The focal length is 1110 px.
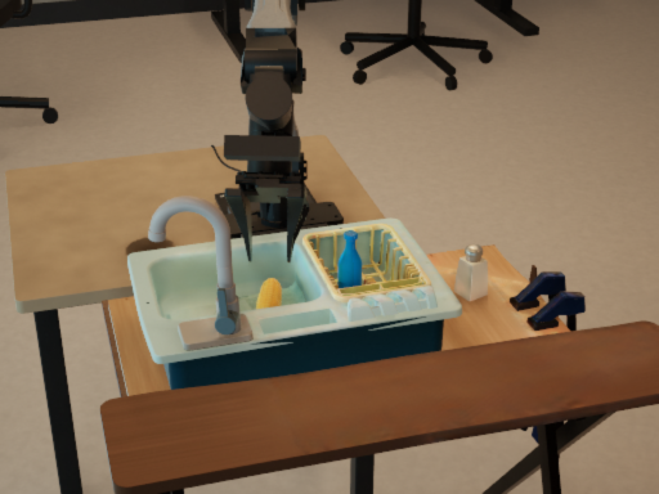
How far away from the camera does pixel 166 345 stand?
4.300 feet

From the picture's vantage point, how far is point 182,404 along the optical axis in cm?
119.0

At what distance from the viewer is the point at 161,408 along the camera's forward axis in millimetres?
1184

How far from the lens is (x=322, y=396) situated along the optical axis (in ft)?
3.944

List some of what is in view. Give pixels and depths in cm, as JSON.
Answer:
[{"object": "faucet spout", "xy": [224, 326], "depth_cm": 129.1}, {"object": "blue bottle", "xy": [349, 270], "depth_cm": 141.7}, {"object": "yellow dish rack", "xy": [386, 286], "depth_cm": 142.9}, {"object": "white shaker", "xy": [466, 277], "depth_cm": 154.6}]

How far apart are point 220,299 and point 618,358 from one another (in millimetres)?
461

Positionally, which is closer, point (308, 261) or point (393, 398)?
point (393, 398)

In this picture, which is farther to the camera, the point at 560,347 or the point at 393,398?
the point at 560,347

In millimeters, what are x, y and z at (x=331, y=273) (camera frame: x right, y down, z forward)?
(3, 37, 1565)

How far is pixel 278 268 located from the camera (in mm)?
1549

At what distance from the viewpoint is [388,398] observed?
1.200 metres

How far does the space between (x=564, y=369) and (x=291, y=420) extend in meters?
0.318

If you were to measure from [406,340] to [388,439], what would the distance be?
0.846 feet

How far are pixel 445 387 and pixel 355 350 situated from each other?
0.180 metres

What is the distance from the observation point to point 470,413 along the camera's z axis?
117.7cm

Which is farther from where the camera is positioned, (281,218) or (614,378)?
(281,218)

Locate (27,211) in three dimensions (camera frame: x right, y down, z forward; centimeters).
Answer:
(-50.4, -5.9, 185.3)

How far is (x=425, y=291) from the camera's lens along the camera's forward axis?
4.537ft
